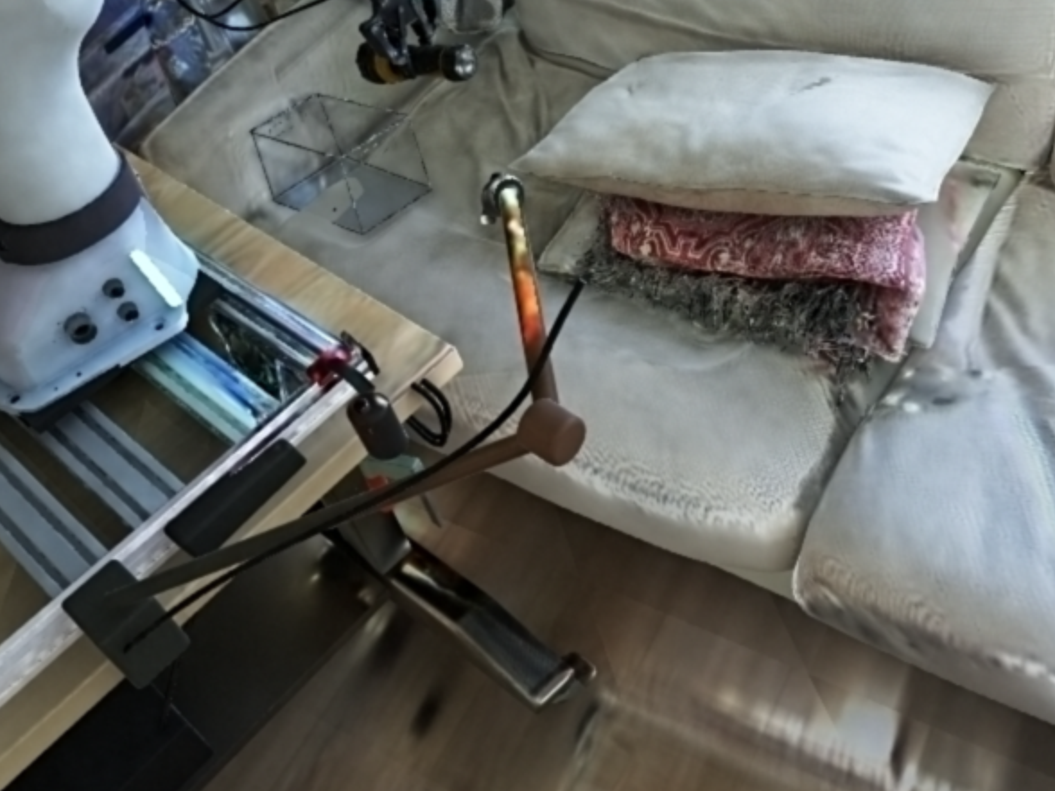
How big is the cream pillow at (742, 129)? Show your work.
True size ≈ 52.5 cm
Endpoints: (563, 118), (965, 144)
Apparent size = √((965 − 563)² + (144 − 118)²) = 403 px
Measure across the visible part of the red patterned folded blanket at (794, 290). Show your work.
True size ≈ 46.2 cm
Endpoints: (571, 278), (923, 297)
Apparent size = √((923 − 571)² + (297 − 278)²) = 353 px
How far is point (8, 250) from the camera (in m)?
0.93
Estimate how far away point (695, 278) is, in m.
1.40
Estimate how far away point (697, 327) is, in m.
1.40
